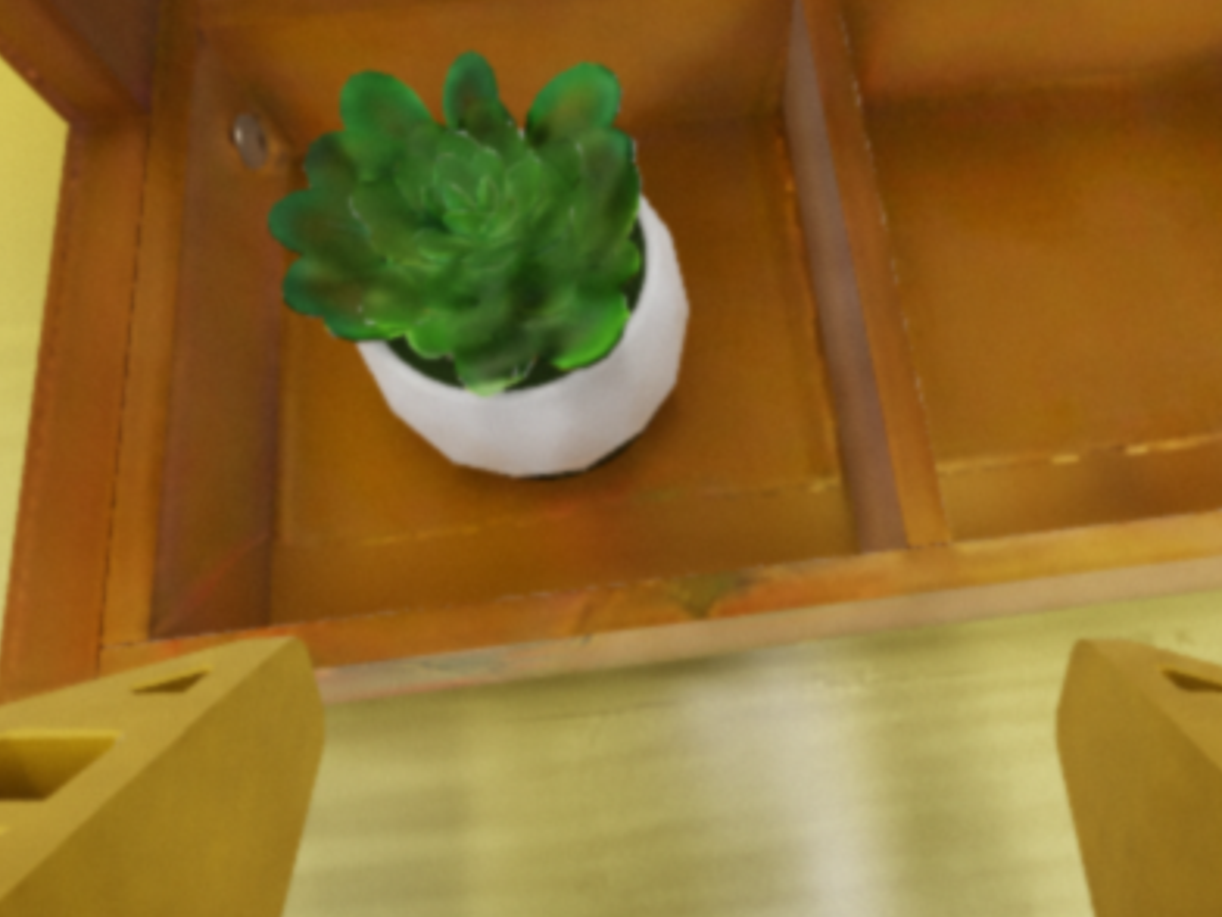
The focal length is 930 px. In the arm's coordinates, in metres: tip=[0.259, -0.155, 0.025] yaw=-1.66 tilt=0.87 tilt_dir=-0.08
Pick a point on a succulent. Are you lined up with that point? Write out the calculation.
Succulent: at (494, 325)
Where the gripper would land if it went straight down: (703, 712)
Gap right in the image: about -0.032 m
Gap up in the image: about 0.053 m
Image right, in the arm's axes = (cos(yaw), sin(yaw)) = (cos(-1.66), sin(-1.66)) = (-0.089, -0.996)
Image up, in the arm's axes = (-sin(yaw), cos(yaw)) = (0.996, -0.089)
Move = gap right * image right + gap up * image up = -0.032 * (-0.089, -0.996) + 0.053 * (0.996, -0.089) = (0.056, 0.027) m
Goal = tip + move = (0.259, -0.155) + (0.056, 0.027) = (0.315, -0.128) m
Length of the move = sqrt(0.056^2 + 0.027^2) = 0.062 m
Lined up (within 0.02 m)? 0.062 >= 0.02, so no
